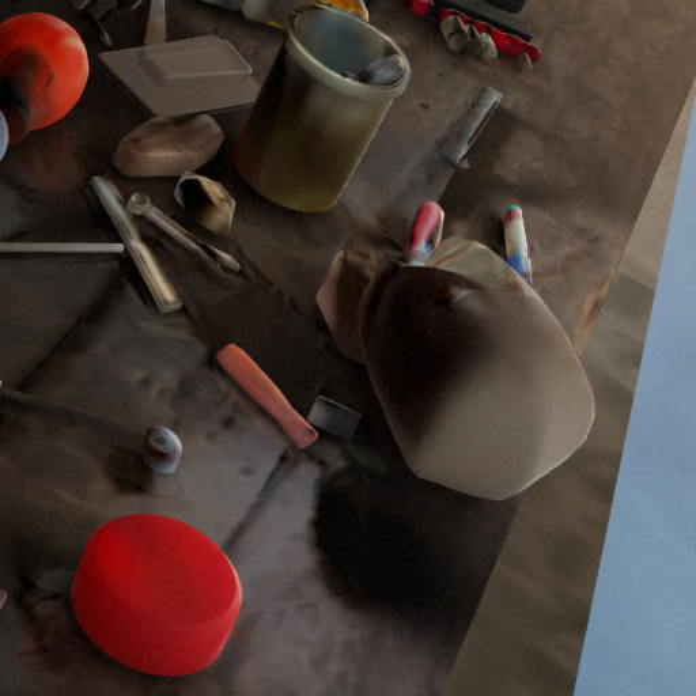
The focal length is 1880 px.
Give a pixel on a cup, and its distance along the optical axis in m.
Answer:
(316, 128), 1.472 m

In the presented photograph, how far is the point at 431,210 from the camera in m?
1.571

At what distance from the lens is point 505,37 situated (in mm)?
1899

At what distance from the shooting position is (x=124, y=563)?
109.7cm

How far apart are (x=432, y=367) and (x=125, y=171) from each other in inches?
12.57

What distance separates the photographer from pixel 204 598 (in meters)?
1.105

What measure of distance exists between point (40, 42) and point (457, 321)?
381mm

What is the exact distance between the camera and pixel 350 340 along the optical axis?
1403 millimetres

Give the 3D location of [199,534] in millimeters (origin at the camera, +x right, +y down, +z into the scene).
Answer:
(-90, 114, 1142)

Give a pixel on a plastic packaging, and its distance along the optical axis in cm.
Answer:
(222, 76), 161.0 cm

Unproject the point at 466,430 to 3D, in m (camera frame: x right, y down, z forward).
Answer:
(0.081, 0.056, 1.279)

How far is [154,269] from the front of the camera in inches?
54.24

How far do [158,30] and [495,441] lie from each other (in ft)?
1.826

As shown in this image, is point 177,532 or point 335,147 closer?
point 177,532

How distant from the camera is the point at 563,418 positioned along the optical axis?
4.320 feet

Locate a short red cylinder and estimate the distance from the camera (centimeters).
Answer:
[162,600], 108.9 centimeters

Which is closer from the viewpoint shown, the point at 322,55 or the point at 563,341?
the point at 563,341

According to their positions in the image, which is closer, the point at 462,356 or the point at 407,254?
the point at 462,356

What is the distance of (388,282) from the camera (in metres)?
1.357

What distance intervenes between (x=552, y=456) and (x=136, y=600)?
0.366 m
